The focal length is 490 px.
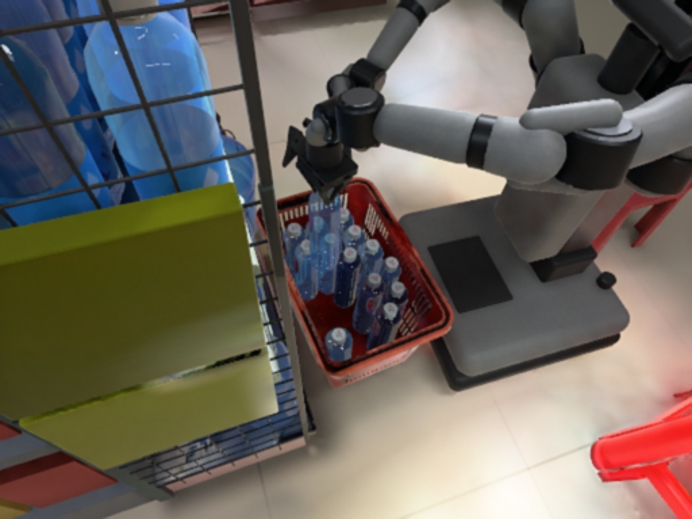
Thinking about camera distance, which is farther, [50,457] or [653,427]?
[653,427]

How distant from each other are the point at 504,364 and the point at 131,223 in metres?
1.016

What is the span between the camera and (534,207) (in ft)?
3.265

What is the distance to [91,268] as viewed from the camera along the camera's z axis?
0.301m

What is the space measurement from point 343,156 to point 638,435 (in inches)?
35.61

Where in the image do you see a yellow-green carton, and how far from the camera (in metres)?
(125, 307), 0.347 metres

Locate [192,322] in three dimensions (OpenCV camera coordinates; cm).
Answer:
(-12.5, 5.1, 39.7)

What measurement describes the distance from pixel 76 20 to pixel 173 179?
0.110 m

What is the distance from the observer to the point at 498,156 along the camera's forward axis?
0.551m

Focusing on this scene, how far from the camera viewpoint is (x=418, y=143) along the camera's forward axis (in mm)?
592

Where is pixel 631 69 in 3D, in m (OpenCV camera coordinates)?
(0.435, -0.289, 0.739)

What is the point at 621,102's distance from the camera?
2.512 feet

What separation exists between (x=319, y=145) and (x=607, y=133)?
38.0 cm

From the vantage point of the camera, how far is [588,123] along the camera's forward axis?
53.1cm

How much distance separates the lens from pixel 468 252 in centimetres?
125.7

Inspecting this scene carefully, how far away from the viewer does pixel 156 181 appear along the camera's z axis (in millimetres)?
343

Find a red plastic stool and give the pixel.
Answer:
(652, 439)

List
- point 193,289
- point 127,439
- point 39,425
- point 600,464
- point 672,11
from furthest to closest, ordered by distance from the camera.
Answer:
point 600,464, point 672,11, point 127,439, point 39,425, point 193,289

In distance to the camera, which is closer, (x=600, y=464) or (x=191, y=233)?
(x=191, y=233)
